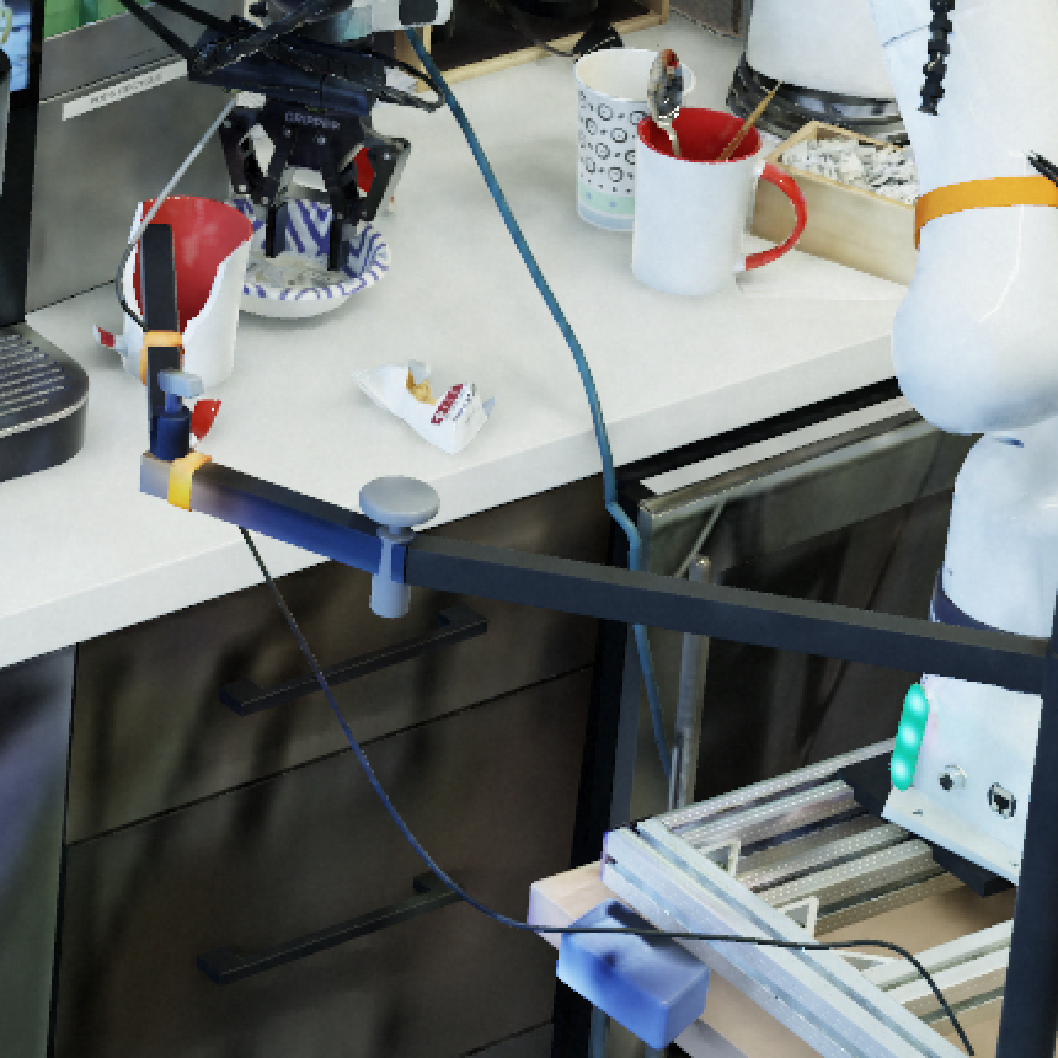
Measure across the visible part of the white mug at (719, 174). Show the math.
Physical size ~ 13.1 cm
Endpoints: (719, 110), (719, 292)
Apparent size = 292 - 110 = 182 px
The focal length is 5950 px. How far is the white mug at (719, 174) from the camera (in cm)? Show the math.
Distance = focal length * physical size / apparent size = 5950 * 13.1 / 182 = 428.3 cm
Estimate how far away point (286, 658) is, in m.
3.973
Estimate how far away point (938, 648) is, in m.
3.265
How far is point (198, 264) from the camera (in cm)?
409.5
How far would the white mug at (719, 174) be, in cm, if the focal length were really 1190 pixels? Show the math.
Distance = focal length * physical size / apparent size = 1190 * 13.1 / 182 = 85.7 cm
